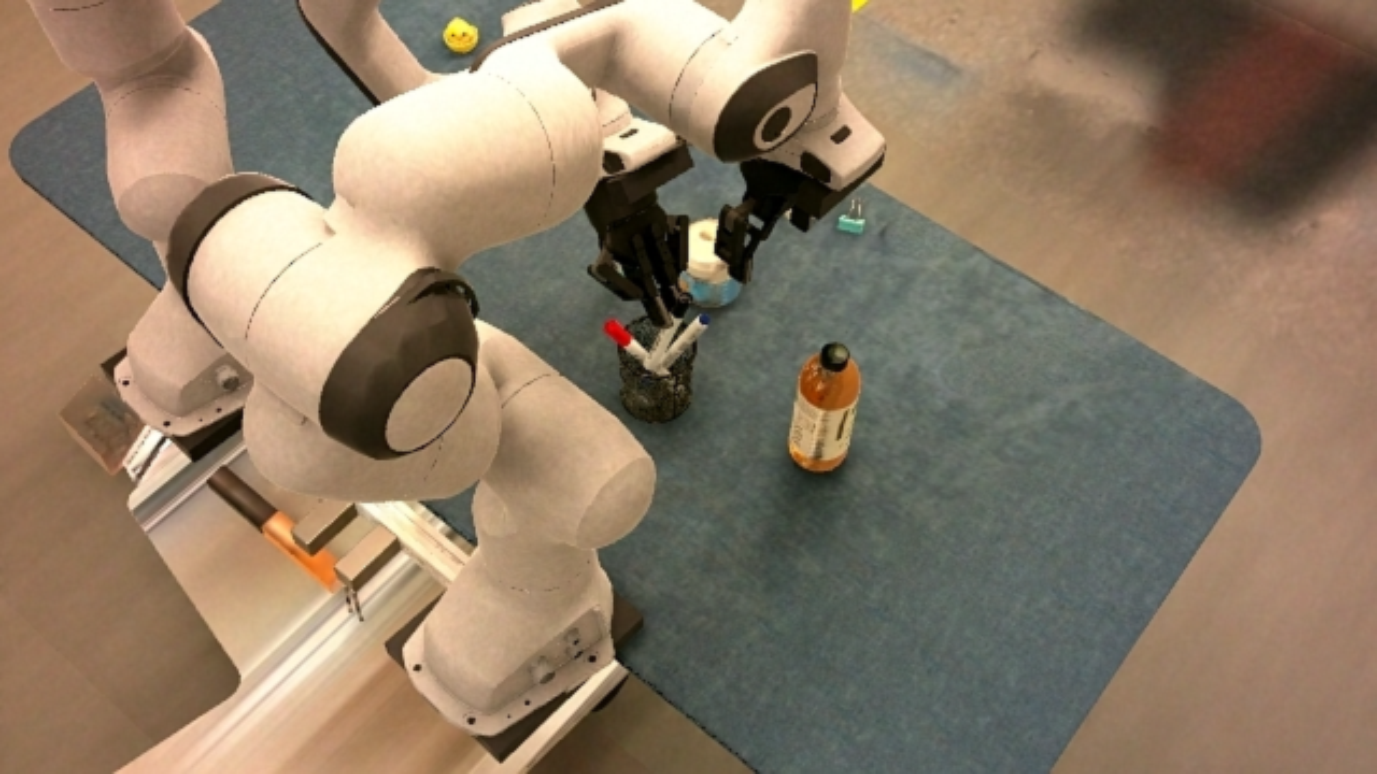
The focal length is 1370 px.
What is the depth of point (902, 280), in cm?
171.3
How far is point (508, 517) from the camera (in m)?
1.158
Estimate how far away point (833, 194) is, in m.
1.164
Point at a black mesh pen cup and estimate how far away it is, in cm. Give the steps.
Position in the image: (655, 405)
Edges: (622, 383), (692, 379)
Span in pixels = √((692 − 622)² + (383 − 379)²) = 70 px
Actual span ≈ 7.9 cm
Distance = focal length × actual span ÷ span in pixels = 1370 × 7.9 ÷ 70 = 154.6 cm
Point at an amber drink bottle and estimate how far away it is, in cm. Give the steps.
Position in the image: (829, 398)
Edges: (794, 407), (853, 419)
Span in pixels = √((853 − 794)² + (419 − 407)²) = 60 px
Actual span ≈ 6.5 cm
Distance = focal length × actual span ÷ span in pixels = 1370 × 6.5 ÷ 60 = 148.4 cm
